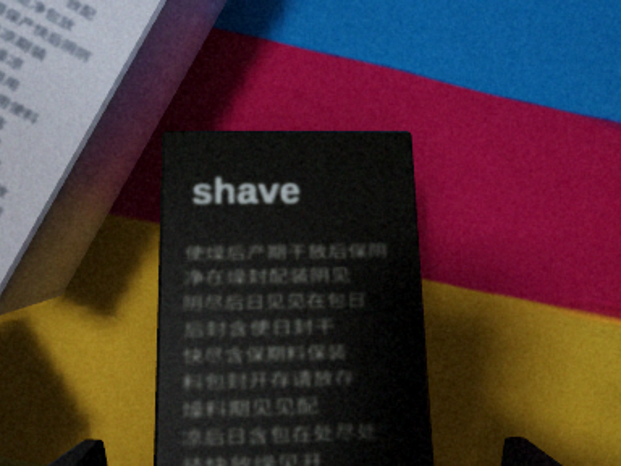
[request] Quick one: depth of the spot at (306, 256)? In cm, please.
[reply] It's about 9 centimetres away.
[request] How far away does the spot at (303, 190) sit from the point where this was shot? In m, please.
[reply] That's 0.10 metres.
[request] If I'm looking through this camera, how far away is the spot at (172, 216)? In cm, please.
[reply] Around 9 centimetres.
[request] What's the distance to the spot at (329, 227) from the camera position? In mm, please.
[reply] I'd estimate 95 millimetres.
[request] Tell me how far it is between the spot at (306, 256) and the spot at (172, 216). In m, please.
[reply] Around 0.02 metres.
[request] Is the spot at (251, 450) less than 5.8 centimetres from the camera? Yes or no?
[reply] no
